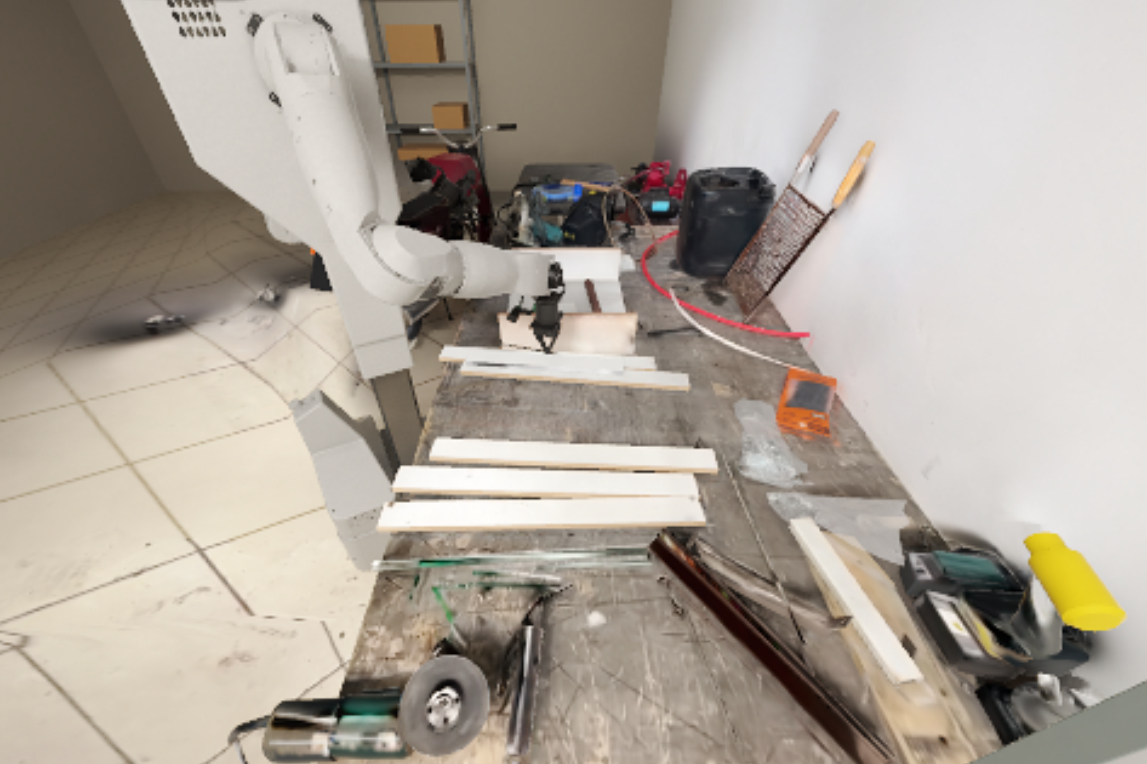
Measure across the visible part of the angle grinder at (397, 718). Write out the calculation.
Physical size ~ 29.6 cm
Edges: (264, 755), (489, 693)
Apparent size = sqrt((489 - 264)**2 + (755 - 693)**2) = 233 px
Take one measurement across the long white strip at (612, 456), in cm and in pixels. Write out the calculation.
Physical size ~ 64.4 cm
Edges: (431, 449), (715, 461)
Apparent size = sqrt((715 - 431)**2 + (461 - 449)**2) = 284 px
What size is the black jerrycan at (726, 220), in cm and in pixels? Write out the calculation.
Physical size ~ 41.6 cm
Edges: (726, 167), (726, 276)
Apparent size = 276 - 167 = 109 px
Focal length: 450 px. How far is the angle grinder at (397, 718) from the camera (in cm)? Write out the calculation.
Depth = focal length * physical size / apparent size = 450 * 29.6 / 233 = 57.2 cm
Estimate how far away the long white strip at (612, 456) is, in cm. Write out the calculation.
Depth = focal length * physical size / apparent size = 450 * 64.4 / 284 = 102.0 cm
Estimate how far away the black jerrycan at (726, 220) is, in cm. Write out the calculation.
Depth = focal length * physical size / apparent size = 450 * 41.6 / 109 = 171.7 cm
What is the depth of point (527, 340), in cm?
136.4
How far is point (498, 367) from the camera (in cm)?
130.9
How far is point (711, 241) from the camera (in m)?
1.652
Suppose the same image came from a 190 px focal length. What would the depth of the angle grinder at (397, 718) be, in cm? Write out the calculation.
Depth = focal length * physical size / apparent size = 190 * 29.6 / 233 = 24.1 cm
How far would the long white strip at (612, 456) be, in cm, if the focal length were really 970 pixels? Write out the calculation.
Depth = focal length * physical size / apparent size = 970 * 64.4 / 284 = 220.0 cm
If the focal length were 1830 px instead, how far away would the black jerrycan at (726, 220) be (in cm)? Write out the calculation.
Depth = focal length * physical size / apparent size = 1830 * 41.6 / 109 = 698.4 cm
